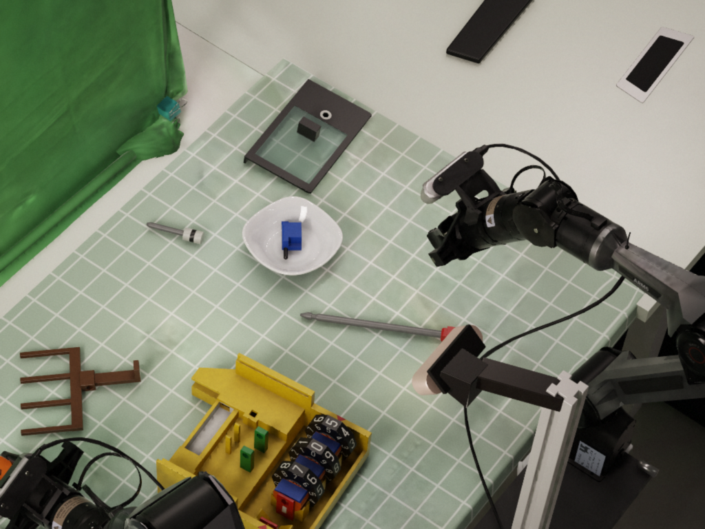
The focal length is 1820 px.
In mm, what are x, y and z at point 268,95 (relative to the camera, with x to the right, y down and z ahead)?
(-125, -251, 2697)

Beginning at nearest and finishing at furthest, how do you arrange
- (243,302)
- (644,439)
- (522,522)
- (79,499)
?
1. (522,522)
2. (79,499)
3. (243,302)
4. (644,439)

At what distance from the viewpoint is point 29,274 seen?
8.092 ft

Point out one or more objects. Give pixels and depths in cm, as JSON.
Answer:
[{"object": "flat black slab", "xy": [489, 31], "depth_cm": 279.4}, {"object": "dial", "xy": [322, 426], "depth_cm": 226.3}, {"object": "cover", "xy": [303, 149], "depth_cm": 262.2}, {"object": "brown forked bar", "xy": [76, 375], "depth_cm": 235.6}, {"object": "white square dish", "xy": [326, 244], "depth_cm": 250.8}]

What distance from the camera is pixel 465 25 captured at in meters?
2.800

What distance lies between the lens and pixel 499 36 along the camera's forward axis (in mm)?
2789

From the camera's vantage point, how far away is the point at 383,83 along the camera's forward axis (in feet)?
8.947

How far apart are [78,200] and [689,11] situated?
1018 millimetres

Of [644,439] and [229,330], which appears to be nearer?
[229,330]

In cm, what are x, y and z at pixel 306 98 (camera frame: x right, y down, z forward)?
(-6.8, -24.5, 267.8)

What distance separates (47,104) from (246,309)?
0.379 m

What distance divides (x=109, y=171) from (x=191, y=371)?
1.158 feet

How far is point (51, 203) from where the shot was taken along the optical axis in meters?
2.515

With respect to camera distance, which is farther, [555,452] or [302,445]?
[302,445]

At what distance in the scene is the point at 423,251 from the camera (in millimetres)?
2531

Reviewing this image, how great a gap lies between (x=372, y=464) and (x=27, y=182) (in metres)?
0.598

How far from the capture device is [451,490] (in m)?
2.294

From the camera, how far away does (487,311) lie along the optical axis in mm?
2473
